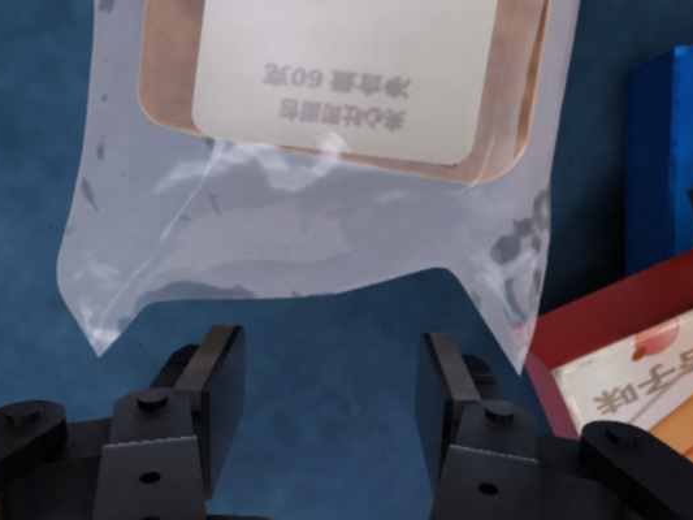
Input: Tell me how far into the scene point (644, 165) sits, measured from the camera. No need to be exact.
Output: 28cm
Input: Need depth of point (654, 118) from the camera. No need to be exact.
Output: 27cm
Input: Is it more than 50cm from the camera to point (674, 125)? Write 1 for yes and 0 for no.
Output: 0
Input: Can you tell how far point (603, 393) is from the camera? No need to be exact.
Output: 21cm
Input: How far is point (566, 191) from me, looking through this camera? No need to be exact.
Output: 30cm
